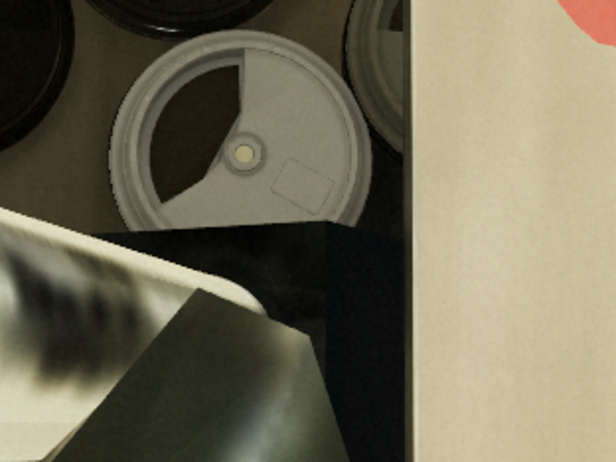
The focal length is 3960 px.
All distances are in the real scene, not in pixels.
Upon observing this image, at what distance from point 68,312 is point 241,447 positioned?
21.5cm

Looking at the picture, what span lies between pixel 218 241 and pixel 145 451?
33.0 cm

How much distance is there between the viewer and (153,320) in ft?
3.651

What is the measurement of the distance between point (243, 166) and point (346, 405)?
8.56 inches

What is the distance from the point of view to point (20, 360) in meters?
1.046

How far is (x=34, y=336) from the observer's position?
3.448 feet

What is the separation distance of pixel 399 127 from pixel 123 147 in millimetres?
98

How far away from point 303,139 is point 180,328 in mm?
516

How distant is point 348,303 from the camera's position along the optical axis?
47.13 inches

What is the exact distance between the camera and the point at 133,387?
0.888 metres

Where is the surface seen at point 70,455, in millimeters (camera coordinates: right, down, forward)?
(-53, 50, 893)

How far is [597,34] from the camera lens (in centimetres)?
96.4

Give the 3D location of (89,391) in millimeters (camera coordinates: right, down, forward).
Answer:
(-60, 44, 1085)

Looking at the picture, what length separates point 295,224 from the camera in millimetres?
1192

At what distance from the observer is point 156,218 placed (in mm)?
1389

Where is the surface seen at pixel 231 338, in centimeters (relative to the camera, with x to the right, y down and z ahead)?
(-1.7, 2.4, 87.4)

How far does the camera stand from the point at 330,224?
1.190 m
